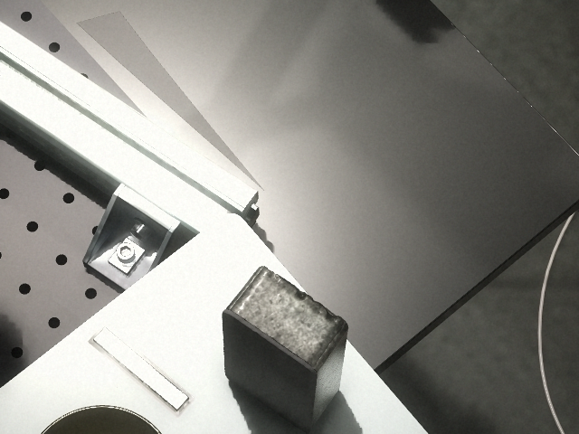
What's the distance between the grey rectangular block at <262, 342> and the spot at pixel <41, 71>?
26 centimetres.
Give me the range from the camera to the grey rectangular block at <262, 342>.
97 centimetres.
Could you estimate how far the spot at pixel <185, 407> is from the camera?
109 centimetres.
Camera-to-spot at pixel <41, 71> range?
116 centimetres.
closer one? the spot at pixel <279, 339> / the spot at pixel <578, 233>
The spot at pixel <279, 339>.
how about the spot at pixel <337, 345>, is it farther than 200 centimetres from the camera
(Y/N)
N.
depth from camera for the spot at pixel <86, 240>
117 centimetres.
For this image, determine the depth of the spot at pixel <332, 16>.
122 centimetres.
